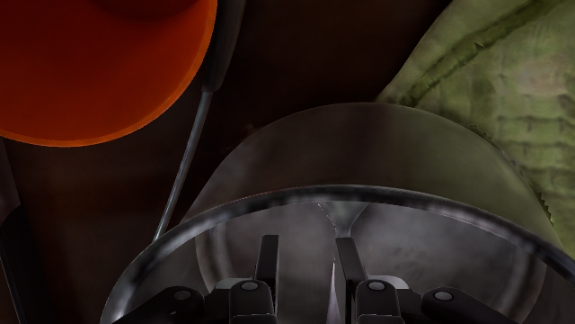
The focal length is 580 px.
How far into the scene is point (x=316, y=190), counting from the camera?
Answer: about 13.1 centimetres
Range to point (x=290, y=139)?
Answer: about 17.6 centimetres
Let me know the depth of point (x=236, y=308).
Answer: about 15.6 centimetres
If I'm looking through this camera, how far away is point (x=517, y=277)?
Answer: about 22.6 centimetres
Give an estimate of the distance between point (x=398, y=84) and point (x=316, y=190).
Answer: about 8.3 centimetres
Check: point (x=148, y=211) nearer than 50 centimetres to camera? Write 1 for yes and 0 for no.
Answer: 1
